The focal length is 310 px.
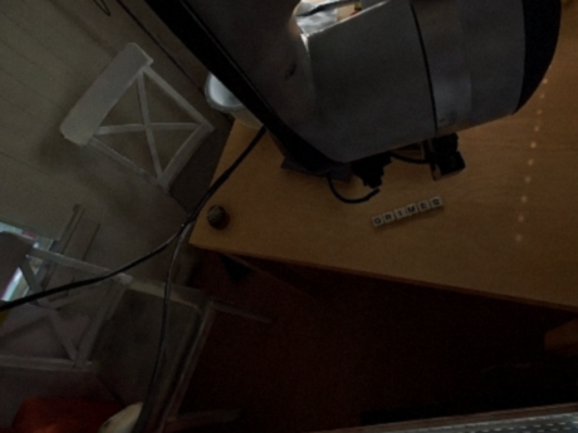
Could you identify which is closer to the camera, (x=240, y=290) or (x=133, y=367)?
(x=133, y=367)

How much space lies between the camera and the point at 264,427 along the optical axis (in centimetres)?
124.5

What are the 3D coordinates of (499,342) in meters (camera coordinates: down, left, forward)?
(0.409, -0.685, 1.040)

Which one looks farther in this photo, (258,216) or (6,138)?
(6,138)

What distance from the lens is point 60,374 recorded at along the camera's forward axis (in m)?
1.076

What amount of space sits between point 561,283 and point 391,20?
461mm

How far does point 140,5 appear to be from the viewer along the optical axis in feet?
4.300

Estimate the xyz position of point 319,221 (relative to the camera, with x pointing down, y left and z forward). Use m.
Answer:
(0.010, -0.063, 0.650)

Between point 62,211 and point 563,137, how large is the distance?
1409mm

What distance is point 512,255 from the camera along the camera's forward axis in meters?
0.481

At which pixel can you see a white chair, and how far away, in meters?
(126, 58), 1.076 meters

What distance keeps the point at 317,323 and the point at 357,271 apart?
815 mm

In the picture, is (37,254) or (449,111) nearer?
(449,111)

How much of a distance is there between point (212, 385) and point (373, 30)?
1553 mm

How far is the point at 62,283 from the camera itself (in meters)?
1.142

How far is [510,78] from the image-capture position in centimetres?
17.1

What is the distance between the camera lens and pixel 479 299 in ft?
3.644

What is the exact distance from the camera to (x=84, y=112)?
3.478ft
